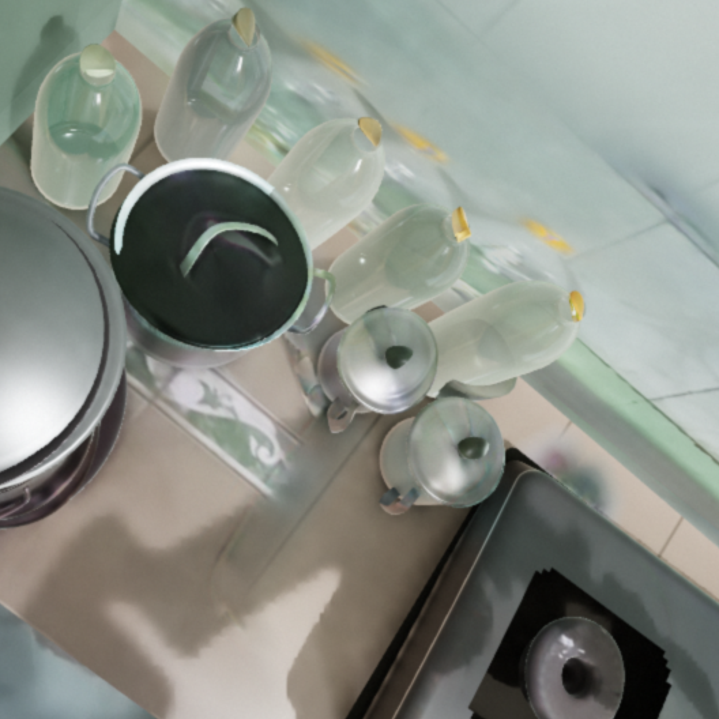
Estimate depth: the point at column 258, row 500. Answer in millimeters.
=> 1084 mm.
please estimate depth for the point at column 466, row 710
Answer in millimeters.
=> 953 mm.
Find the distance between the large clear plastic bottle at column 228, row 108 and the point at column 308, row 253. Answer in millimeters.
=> 162 mm.
